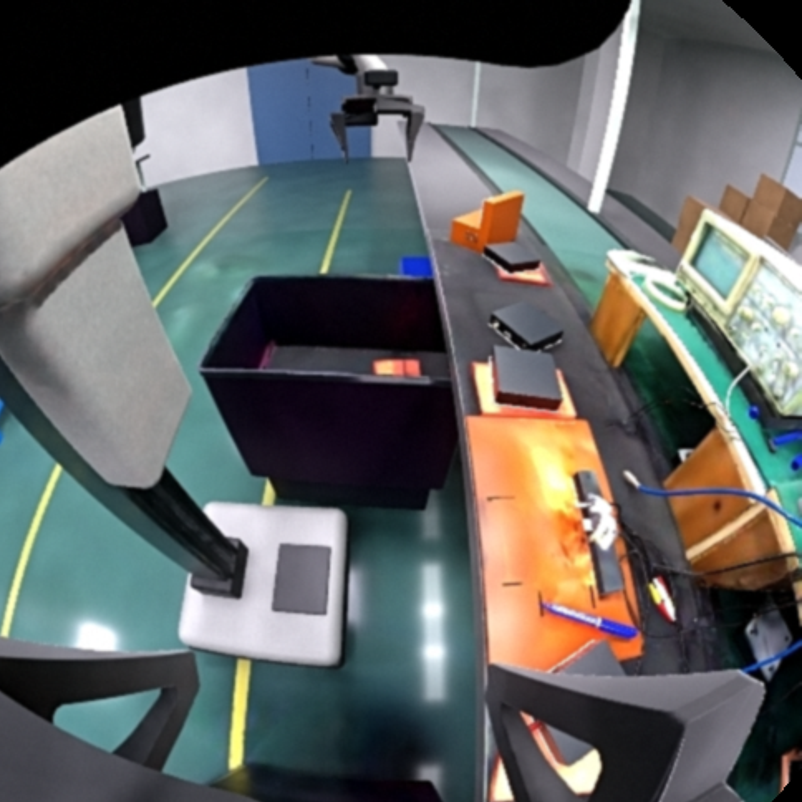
The horizontal offset in the image from the tool tip to the orange board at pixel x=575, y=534 is 10.4 inches right.
The lateral shift required before the jaws line up with the spot at pixel x=522, y=527 is 7.5 inches right.
The end-effector-frame vertical offset from the gripper line to the spot at pixel x=73, y=207 comes out to 9.8 inches up.
